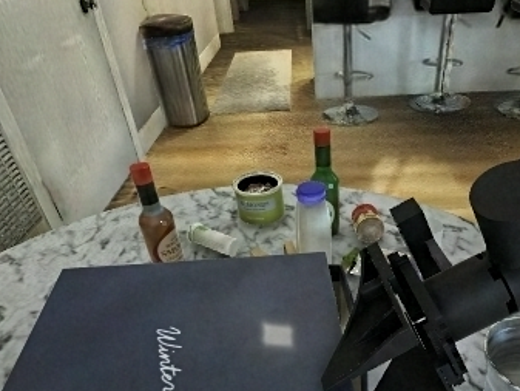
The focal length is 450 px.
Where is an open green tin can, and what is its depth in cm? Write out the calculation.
Location: (253, 195)
Endpoints: (236, 200), (282, 195)
Size in the image = √((282 − 236)² + (200 − 195)²) = 46 px
Real size ≈ 7.8 cm
Distance = focal length × real size / size in the image = 450 × 7.8 / 46 = 76.3 cm
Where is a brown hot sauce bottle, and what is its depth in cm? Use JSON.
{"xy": [155, 238], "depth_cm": 64.0}
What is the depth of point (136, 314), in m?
0.415
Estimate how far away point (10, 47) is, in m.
1.665
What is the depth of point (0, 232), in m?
1.383
